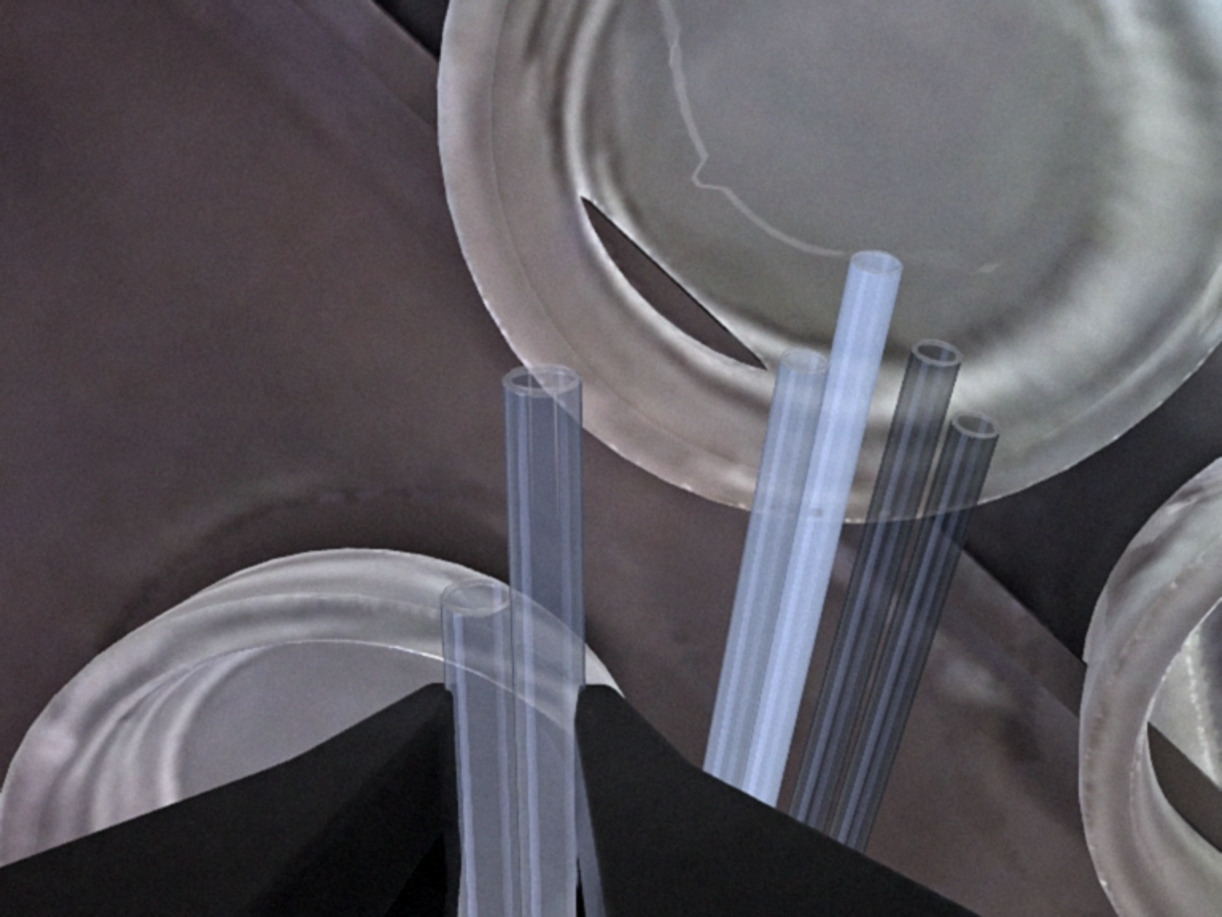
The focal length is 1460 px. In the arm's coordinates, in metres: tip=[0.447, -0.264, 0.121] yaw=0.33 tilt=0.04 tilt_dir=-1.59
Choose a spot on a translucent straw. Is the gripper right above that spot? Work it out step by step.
Translucent straw: pixel (732, 745)
Where the gripper would land: (565, 378)
Error right in the image ≈ 0.024 m
Error up in the image ≈ -0.044 m
Image right, in the arm's axes = (cos(yaw), sin(yaw)) = (cos(0.33), sin(0.33)) = (0.946, 0.324)
Image up, in the arm's axes = (-sin(yaw), cos(yaw)) = (-0.324, 0.946)
Move = error right × image right + error up × image up = 0.024 × (0.946, 0.324) + (-0.044) × (-0.324, 0.946) = (0.037, -0.034) m
Target = tip + move = (0.447, -0.264) + (0.037, -0.034) = (0.484, -0.298) m
Length of the move = √(0.037² + (-0.034)²) = 0.050 m
Lined up (within 0.02 m)? 0.050 ≥ 0.02, so no
